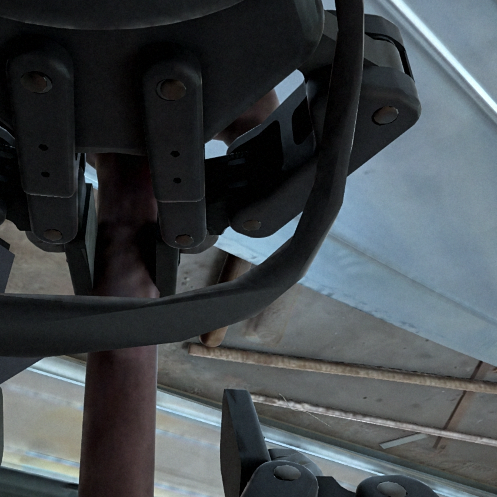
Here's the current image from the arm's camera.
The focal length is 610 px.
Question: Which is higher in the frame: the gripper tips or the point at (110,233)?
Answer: the point at (110,233)

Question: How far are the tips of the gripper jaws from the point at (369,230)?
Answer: 0.390m

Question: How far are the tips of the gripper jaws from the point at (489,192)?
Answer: 0.433m

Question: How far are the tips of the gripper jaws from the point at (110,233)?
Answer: 0.060m

